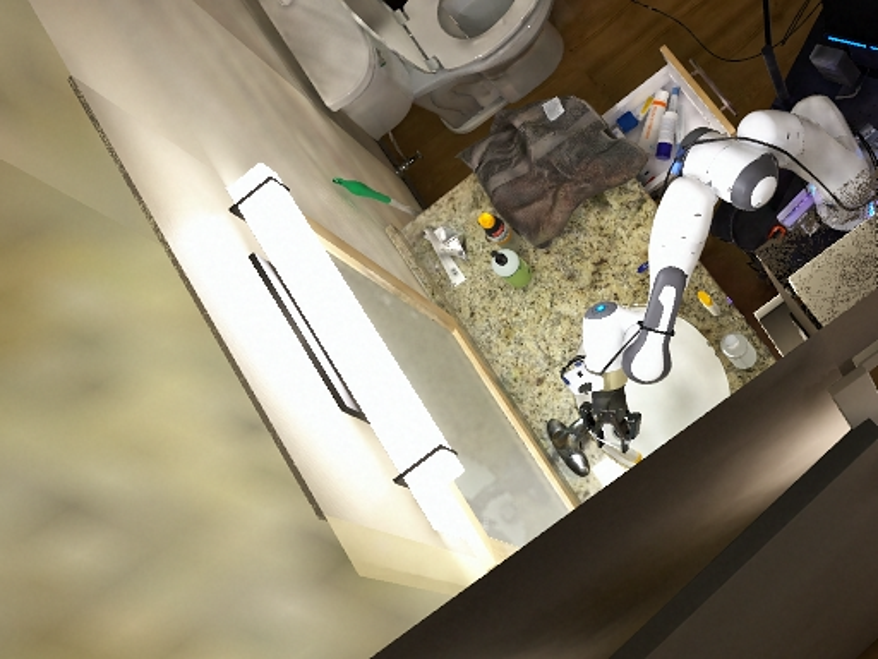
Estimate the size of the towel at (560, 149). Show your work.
Actual size ~ 34.3 cm
Endpoints: (498, 212), (597, 113)
Size in the image = sqrt((597 - 498)**2 + (212 - 113)**2) = 140 px
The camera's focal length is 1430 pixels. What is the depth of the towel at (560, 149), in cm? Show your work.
Distance = focal length * actual size / size in the image = 1430 * 34.3 / 140 = 350.3 cm
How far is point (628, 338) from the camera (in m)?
2.92
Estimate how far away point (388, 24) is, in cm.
417.1
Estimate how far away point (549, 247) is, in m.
3.50
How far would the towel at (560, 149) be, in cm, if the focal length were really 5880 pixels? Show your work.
Distance = focal length * actual size / size in the image = 5880 * 34.3 / 140 = 1440.6 cm
